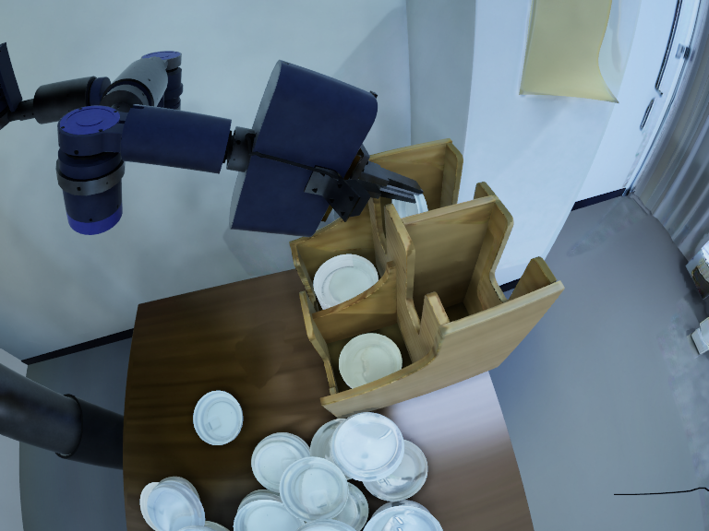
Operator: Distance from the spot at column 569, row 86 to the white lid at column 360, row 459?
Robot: 36.5 inches.
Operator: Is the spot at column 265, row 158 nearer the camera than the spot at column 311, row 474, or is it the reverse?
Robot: The spot at column 265, row 158.
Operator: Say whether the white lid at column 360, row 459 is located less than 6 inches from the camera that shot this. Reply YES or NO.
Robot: NO.
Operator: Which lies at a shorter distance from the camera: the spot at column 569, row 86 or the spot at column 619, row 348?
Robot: The spot at column 569, row 86.
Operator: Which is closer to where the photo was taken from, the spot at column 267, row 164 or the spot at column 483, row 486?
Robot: The spot at column 267, row 164.
